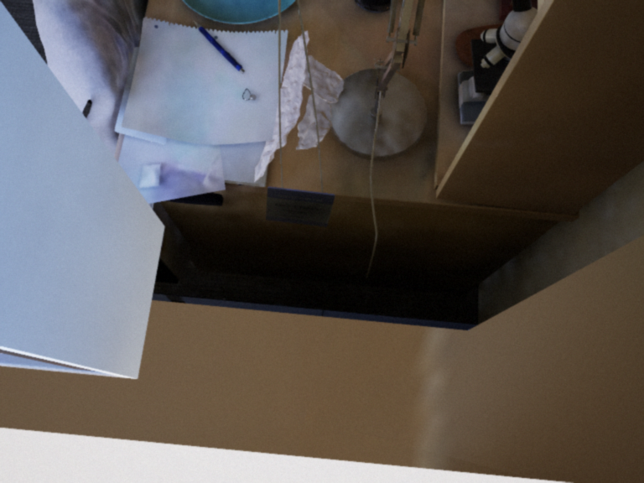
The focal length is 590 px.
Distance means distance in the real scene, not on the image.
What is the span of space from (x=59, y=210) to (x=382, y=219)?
2.292 ft

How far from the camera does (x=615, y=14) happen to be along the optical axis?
0.554 metres

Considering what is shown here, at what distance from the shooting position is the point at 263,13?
1116mm

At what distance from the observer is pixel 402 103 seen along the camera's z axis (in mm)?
1058

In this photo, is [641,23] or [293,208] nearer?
[641,23]

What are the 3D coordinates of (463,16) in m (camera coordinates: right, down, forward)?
(0.268, -0.426, 1.122)

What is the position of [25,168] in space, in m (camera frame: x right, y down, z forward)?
(-0.263, -0.064, 0.527)

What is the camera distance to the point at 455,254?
137.5 cm

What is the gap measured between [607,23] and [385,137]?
1.641ft

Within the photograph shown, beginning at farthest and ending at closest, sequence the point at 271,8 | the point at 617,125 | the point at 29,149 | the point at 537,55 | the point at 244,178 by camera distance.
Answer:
the point at 271,8 → the point at 244,178 → the point at 617,125 → the point at 537,55 → the point at 29,149

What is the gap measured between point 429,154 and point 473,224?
7.62 inches

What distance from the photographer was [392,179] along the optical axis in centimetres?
104.2

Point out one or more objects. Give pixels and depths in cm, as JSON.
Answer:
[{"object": "pen", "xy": [226, 54], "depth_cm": 107.4}, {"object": "desk lamp", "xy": [396, 121], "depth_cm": 104.8}]

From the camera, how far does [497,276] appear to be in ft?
4.915

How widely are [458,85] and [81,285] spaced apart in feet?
2.401

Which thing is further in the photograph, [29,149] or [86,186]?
[86,186]

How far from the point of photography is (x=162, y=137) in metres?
1.037

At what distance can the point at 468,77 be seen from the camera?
1.048 m
